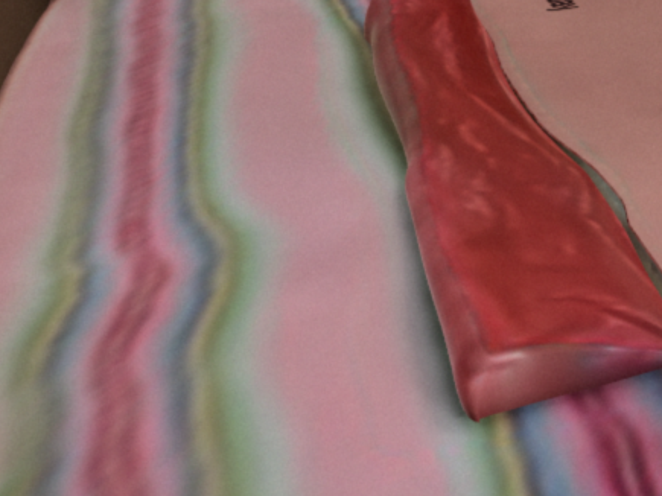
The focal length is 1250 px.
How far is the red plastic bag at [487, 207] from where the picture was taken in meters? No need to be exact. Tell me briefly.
Roughly 0.59 m from the viewpoint.
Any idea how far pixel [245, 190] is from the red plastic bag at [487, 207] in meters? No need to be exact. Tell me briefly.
About 0.16 m, straight-line.
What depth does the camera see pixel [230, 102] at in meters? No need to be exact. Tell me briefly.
It's about 0.81 m away.
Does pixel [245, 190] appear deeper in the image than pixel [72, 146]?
No.
